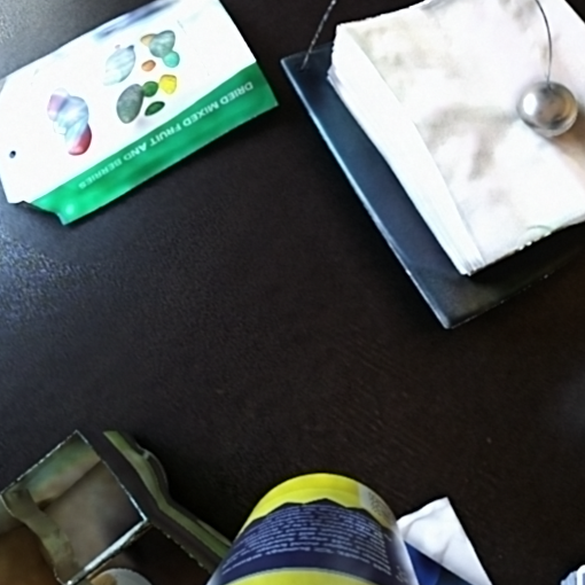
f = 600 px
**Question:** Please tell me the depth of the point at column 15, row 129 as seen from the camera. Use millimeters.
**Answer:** 423

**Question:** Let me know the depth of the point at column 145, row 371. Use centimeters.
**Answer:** 38.8

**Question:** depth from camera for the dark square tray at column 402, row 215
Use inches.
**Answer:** 15.0

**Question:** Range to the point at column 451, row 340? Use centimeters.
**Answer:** 39.4

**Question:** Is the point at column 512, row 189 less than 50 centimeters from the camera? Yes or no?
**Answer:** Yes.

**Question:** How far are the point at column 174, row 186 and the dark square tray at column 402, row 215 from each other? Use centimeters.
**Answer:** 16.1

